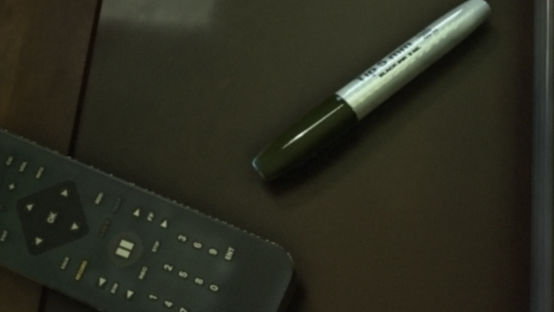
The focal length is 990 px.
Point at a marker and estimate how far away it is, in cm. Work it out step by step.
Position in the image: (403, 58)
Edges: (349, 105), (488, 4)
Size in the image = sqrt((488 - 349)^2 + (105 - 4)^2) = 172 px
Actual size: about 8.4 cm
Depth = focal length * actual size / size in the image = 990 * 8.4 / 172 = 48.3 cm
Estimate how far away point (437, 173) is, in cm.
46.2
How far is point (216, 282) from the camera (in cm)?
42.3
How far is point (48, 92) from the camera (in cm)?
49.6
